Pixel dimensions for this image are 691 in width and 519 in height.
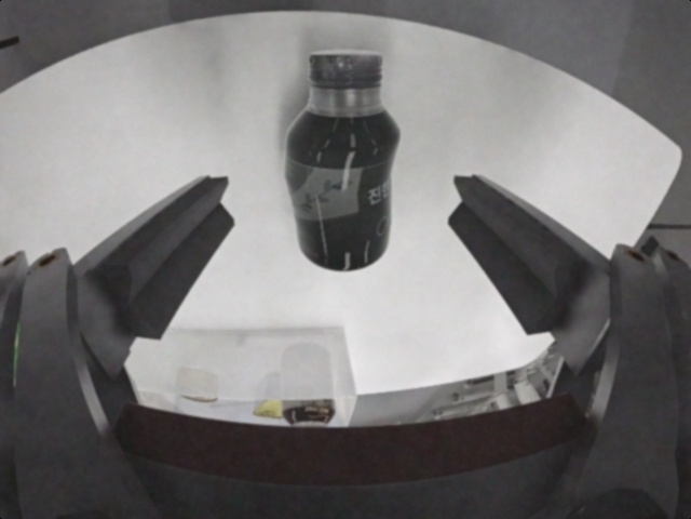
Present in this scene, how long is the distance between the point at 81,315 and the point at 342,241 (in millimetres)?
142

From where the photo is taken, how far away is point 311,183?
0.486 feet

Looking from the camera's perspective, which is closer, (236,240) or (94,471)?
(94,471)

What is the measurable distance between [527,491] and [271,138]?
210 mm

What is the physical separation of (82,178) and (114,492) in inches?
10.96

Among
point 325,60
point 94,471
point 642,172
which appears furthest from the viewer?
point 642,172

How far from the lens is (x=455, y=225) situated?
101 millimetres

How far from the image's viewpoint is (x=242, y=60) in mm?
146

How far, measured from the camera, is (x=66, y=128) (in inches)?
5.59

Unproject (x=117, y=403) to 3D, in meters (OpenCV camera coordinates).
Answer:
(-0.044, 0.028, 0.041)

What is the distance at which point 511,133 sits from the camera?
7.76 inches

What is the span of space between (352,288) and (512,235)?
0.25 m

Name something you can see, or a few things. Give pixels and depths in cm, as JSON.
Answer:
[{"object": "black bottle", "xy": [357, 197], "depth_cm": 15.3}]

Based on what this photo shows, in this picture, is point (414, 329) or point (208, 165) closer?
point (208, 165)

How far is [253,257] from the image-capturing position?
10.30 inches

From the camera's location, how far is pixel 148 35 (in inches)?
4.68

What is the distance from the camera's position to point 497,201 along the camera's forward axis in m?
0.07

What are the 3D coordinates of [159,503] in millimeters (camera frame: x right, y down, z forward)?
(-14, 18, 13)
